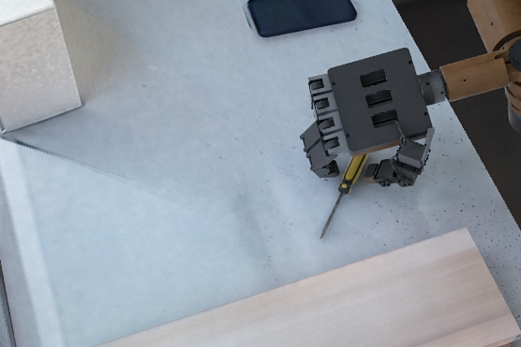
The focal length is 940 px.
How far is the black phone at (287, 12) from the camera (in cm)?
161.9
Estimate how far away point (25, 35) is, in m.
1.316
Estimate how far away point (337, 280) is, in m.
1.247
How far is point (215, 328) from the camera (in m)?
1.207
